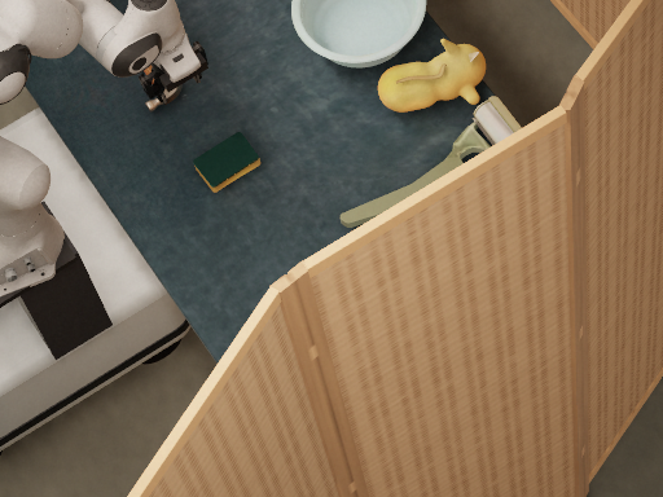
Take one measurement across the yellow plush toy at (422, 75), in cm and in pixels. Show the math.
True size ≈ 20.9 cm
Edge pixels: (379, 80), (485, 68)
Size in pixels = sqrt((485 - 379)^2 + (80 - 68)^2) = 107 px
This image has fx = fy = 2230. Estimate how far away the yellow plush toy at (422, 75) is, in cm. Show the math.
Distance = focal length * true size / size in pixels = 2230 * 20.9 / 107 = 435.6 cm
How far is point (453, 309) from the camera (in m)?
3.578
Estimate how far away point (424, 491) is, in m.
4.167
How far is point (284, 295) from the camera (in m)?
3.167
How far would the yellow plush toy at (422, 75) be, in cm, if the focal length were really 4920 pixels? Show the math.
Distance = focal length * true size / size in pixels = 4920 * 20.9 / 107 = 961.0 cm
